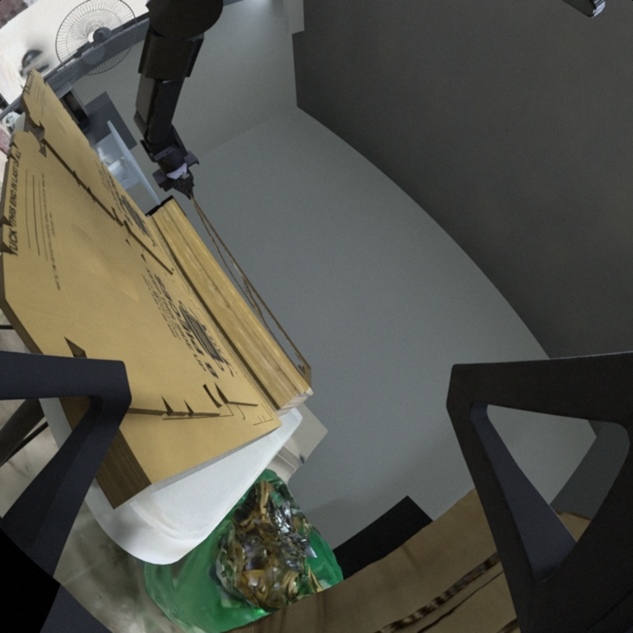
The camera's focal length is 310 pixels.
[request] How far away from the viewer does the stand fan at [92, 55] sit?
[reply] 862 mm
[request] Along the optical axis, what's the offset from point [110, 449] to point [176, 84]?
[reply] 262 mm
[request] Of point [65, 137] and point [169, 619], which sits deeper in the scene?
[reply] point [169, 619]
[request] How much distance separates the camera from point [115, 476]?
[reply] 91 mm
[request] Assess if point [458, 383] is at a larger distance from the camera than point [177, 151].
[reply] no
[request] How far would I have to move to get from point [115, 476] to the stand fan at [92, 55] in a straight line?
[reply] 1922 mm
